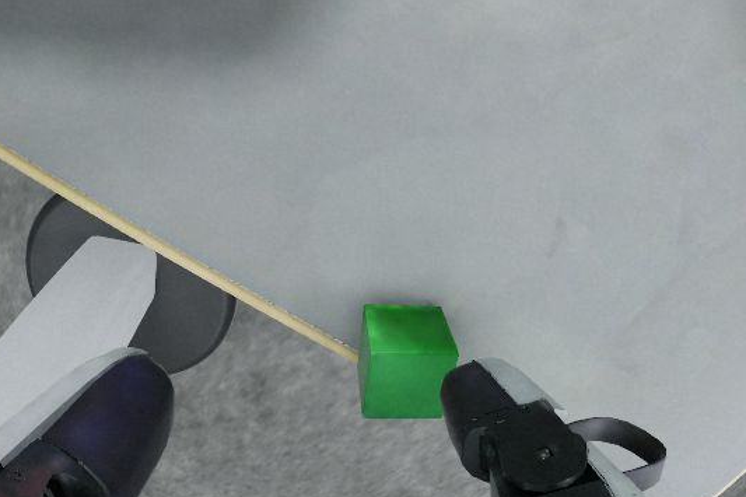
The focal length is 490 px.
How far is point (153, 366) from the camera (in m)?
0.107
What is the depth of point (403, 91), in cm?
18.4
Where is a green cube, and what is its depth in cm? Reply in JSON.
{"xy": [414, 342], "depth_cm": 20.8}
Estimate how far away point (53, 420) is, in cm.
8.3
